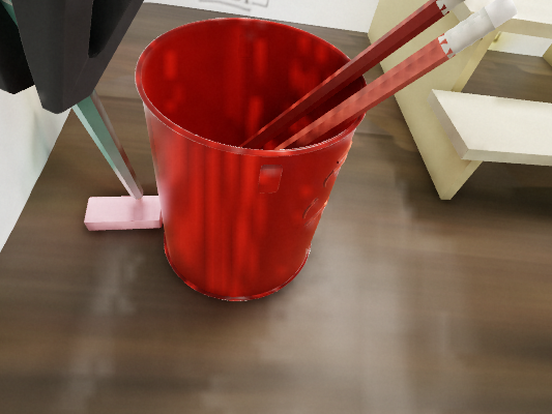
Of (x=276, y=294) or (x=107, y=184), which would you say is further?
(x=107, y=184)

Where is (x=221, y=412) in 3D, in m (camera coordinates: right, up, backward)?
(-0.027, -0.103, -0.178)

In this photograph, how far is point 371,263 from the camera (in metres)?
0.239

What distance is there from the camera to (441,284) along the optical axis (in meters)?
0.235

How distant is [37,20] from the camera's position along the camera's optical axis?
0.061m

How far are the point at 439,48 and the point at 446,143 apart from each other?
187mm

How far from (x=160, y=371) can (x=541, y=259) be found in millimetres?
277

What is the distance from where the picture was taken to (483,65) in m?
0.435

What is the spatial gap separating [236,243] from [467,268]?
17.7cm

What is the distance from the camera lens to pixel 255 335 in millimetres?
202

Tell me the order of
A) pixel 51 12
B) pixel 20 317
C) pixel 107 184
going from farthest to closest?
pixel 107 184 → pixel 20 317 → pixel 51 12

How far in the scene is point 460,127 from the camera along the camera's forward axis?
233mm

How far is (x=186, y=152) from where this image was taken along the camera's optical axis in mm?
130

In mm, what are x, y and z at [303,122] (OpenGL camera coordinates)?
(17, 51, -211)

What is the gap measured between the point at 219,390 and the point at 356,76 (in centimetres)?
17.0

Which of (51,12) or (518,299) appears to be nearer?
(51,12)

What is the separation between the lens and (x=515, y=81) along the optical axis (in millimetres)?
421
